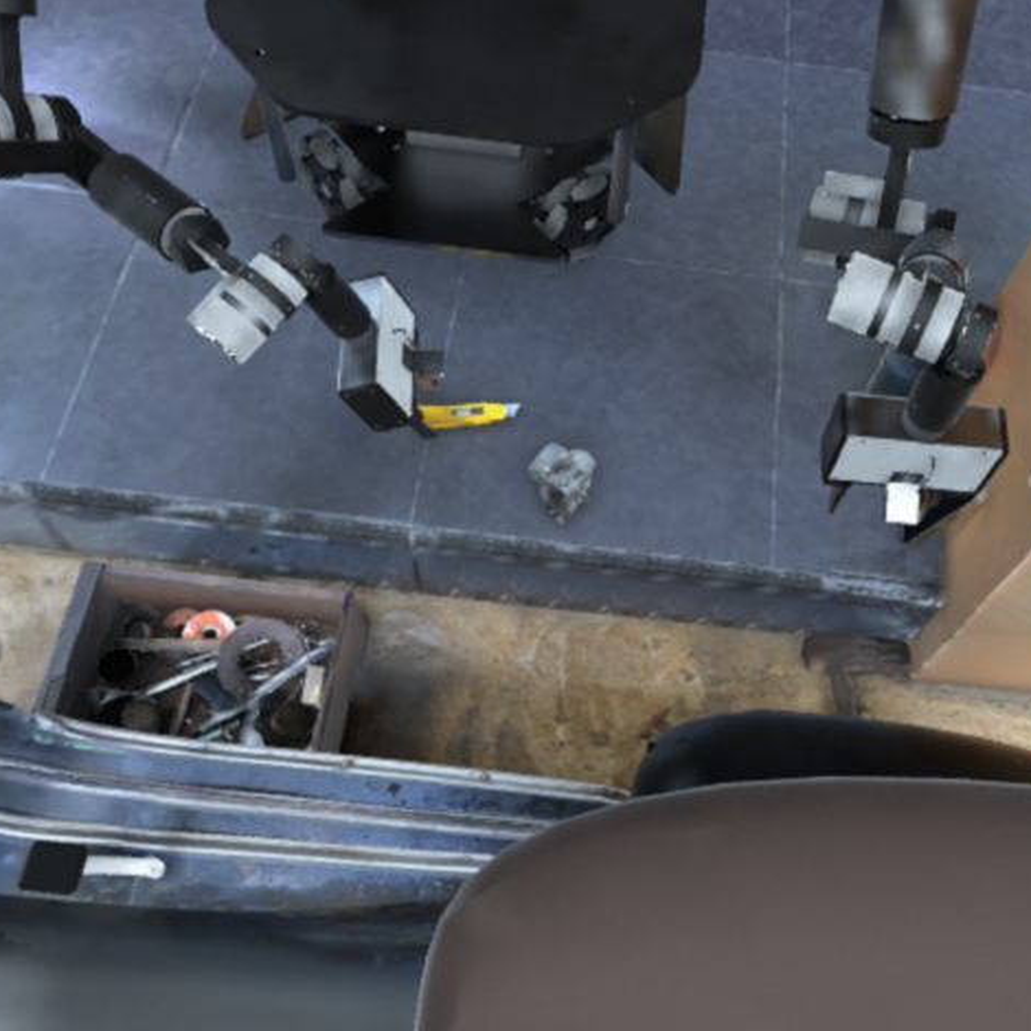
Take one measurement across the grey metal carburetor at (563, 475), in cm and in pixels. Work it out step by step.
Actual span ≈ 7.9 cm
Opposite edges: (543, 449), (586, 504)
Span in the image = √((586 − 543)² + (504 − 449)²) = 70 px
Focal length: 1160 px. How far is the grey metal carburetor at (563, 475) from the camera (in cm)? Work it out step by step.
Depth = focal length × actual span ÷ span in the image = 1160 × 7.9 ÷ 70 = 130.9 cm
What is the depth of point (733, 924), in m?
0.54
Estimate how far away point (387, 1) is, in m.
1.24
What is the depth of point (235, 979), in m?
0.93
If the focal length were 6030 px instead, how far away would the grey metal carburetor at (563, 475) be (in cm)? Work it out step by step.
Depth = focal length × actual span ÷ span in the image = 6030 × 7.9 ÷ 70 = 680.5 cm
